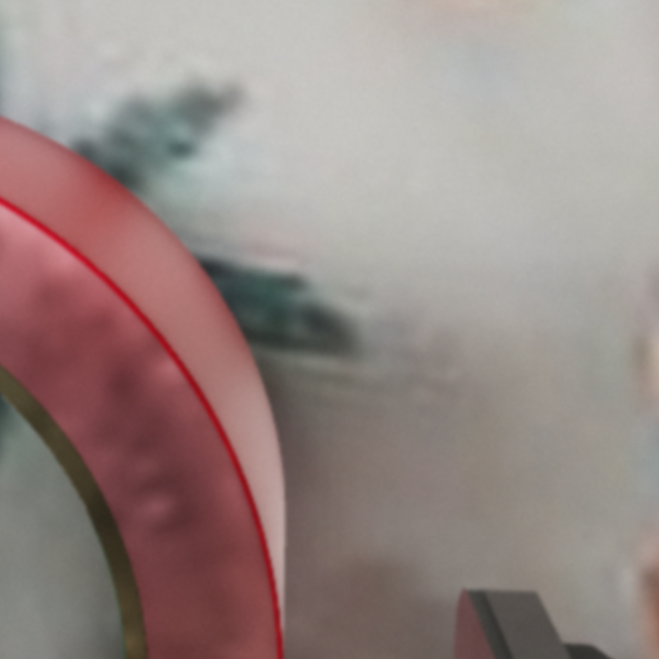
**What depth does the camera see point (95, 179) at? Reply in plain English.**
The z-distance from the camera to point (95, 179) is 170 mm.

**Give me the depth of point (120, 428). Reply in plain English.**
The scene depth at point (120, 428) is 138 mm.

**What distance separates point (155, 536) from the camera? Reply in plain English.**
The depth of point (155, 536) is 141 mm.

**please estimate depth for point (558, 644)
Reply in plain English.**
The range from the camera to point (558, 644) is 139 mm.

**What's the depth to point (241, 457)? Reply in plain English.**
Looking through the camera, point (241, 457) is about 143 mm away.

